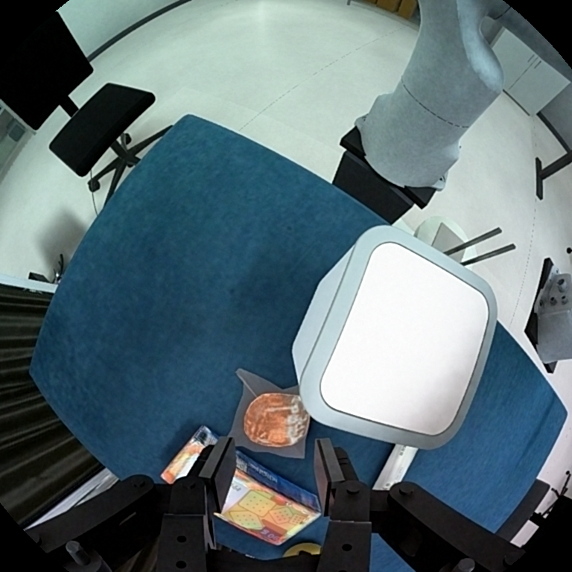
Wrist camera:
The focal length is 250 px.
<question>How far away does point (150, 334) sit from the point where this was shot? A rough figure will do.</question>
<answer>approx. 30 centimeters</answer>
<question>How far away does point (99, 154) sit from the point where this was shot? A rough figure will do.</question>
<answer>approx. 65 centimeters</answer>
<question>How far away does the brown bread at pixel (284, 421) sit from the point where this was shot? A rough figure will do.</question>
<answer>approx. 27 centimeters</answer>
